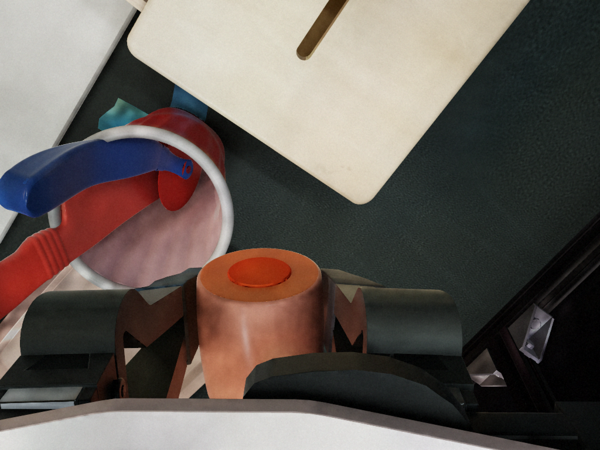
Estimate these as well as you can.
So how far away from us is the surface at x=449, y=169 in this picture? [cm] Format: JSON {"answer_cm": 45.6}
So how far away from us is the surface at x=309, y=143 in this picture? [cm] Format: JSON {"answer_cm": 33.1}
So how far away from us is the surface at x=268, y=154 in this picture? [cm] Format: JSON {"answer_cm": 45.2}
So how far away from us is the surface at x=11, y=387 in this picture? [cm] Format: JSON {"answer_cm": 11.9}
So how far away from us is the surface at x=139, y=173 in this picture? [cm] Format: JSON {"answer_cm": 35.9}
So how far away from us is the surface at x=410, y=172 in this picture? [cm] Format: JSON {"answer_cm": 45.7}
